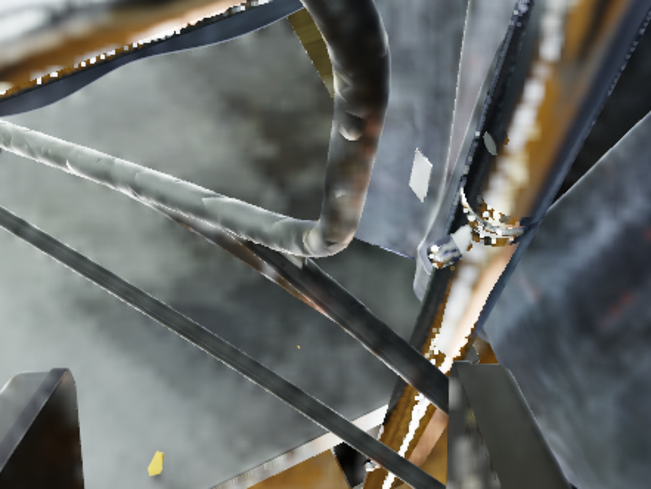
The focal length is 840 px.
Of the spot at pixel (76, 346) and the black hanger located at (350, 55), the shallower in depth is the black hanger located at (350, 55).
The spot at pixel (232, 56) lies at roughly 59.4 centimetres from the camera.
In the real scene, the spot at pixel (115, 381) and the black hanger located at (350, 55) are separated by 43.7 centimetres, point to point.
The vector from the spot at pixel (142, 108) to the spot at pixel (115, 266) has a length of 11.7 centimetres.
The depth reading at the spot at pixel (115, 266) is 52.8 centimetres.
